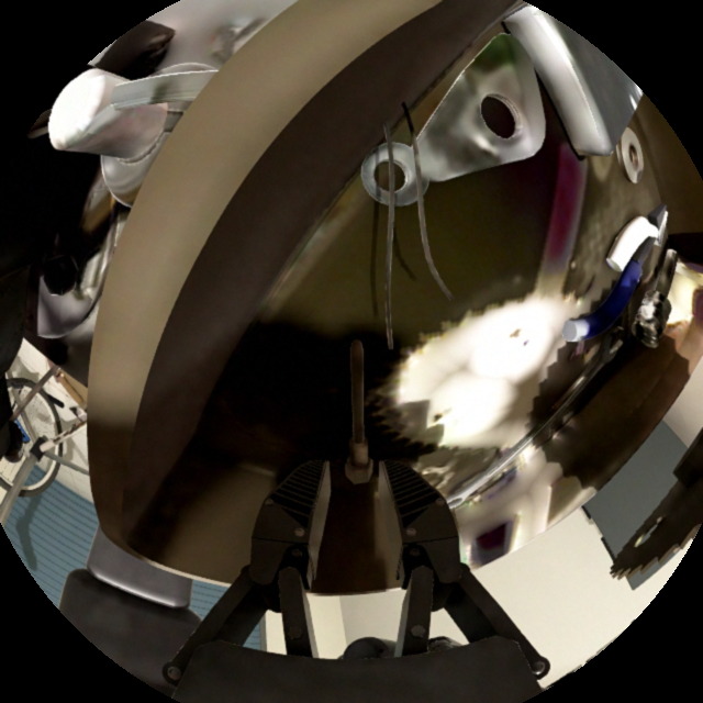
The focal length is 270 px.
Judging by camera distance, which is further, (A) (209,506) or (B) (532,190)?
(A) (209,506)

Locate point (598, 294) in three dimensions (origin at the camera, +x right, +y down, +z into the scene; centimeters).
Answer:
(15.7, -3.6, 11.8)

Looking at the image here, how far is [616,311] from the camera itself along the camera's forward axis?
0.11 meters

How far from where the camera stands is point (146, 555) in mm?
69

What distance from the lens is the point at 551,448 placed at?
0.18 metres

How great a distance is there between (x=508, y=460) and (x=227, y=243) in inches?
9.15

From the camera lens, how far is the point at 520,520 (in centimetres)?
17.5

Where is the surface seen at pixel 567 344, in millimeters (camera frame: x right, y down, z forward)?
(138, -5, 133)

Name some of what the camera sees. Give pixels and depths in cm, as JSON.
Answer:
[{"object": "metal hanger plate", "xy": [464, 153], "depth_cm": 7.3}]

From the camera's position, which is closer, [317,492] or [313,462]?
[317,492]

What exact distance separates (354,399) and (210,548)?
10.7cm

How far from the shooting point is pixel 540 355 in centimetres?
13.3

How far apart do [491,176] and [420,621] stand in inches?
6.08

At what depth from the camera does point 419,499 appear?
103mm

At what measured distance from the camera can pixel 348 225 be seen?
0.09 metres

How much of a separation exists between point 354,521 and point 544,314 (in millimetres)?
172

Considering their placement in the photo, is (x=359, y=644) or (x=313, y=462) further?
(x=359, y=644)

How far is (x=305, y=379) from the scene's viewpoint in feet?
0.39
